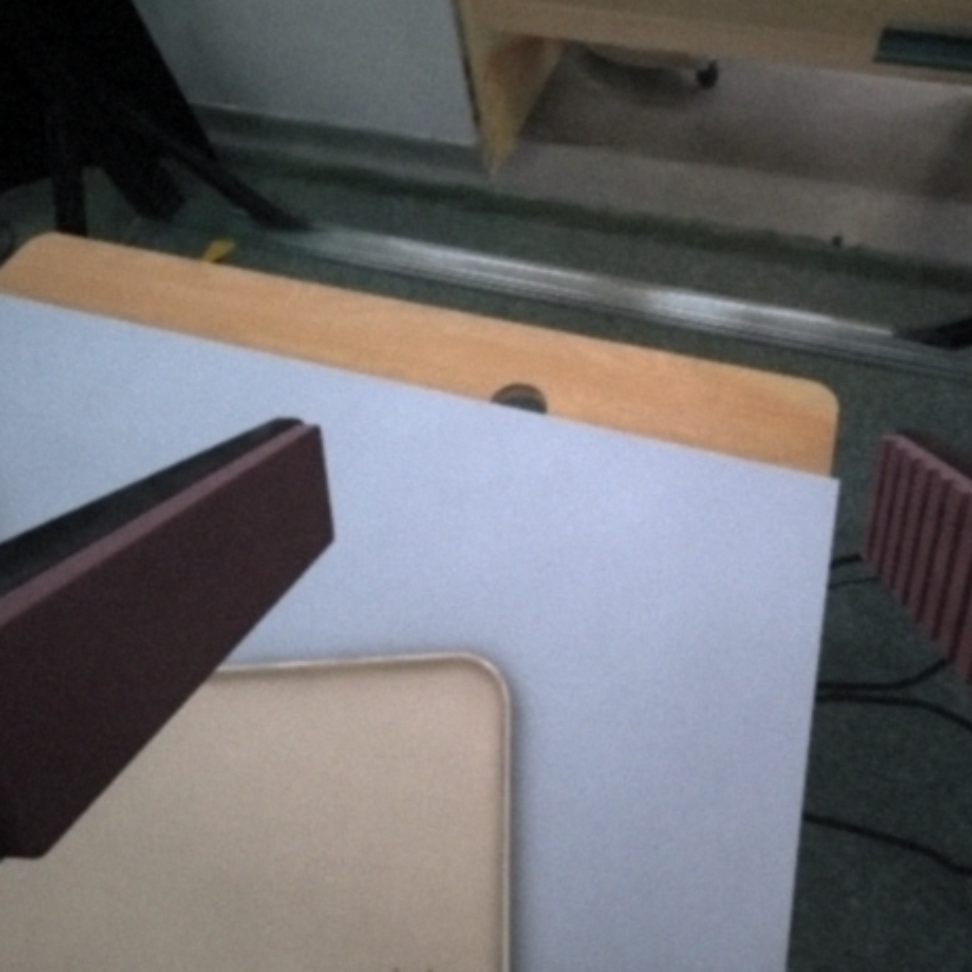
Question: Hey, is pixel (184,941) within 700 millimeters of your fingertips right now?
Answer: Yes

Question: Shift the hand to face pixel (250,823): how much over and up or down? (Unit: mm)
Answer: Left: 196 millimeters; down: 274 millimeters

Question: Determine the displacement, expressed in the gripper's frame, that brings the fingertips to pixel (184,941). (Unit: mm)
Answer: Left: 216 millimeters; down: 311 millimeters; forward: 123 millimeters

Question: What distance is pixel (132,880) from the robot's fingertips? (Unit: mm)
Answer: 414 millimeters

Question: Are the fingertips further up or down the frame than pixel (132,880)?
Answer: Up

